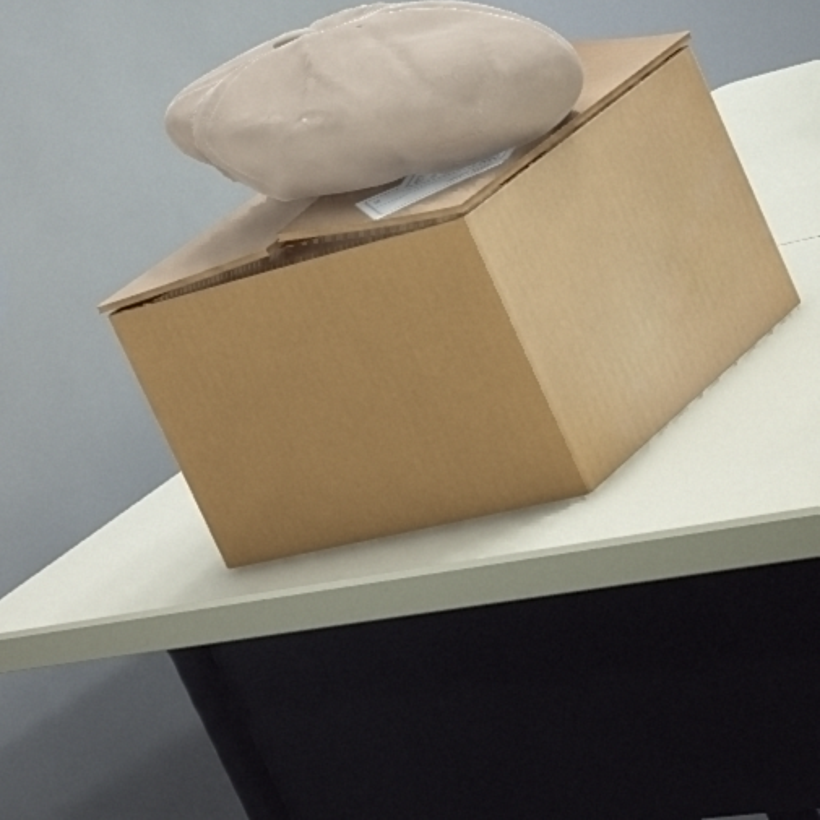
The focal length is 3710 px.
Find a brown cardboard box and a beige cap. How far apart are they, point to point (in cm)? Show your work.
Brown cardboard box: at (590, 281), depth ≈ 179.5 cm
Beige cap: at (374, 125), depth ≈ 176.5 cm
Gap across the image ≈ 12.9 cm
Depth gap = 179.5 - 176.5 = 3.0 cm
Total distance = sqrt(gap across the image^2 + depth gap^2) = sqrt(12.9^2 + 3.0^2) = 13.2 cm
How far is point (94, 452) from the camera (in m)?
2.224
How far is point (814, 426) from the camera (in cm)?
171.1
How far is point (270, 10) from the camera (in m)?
2.388
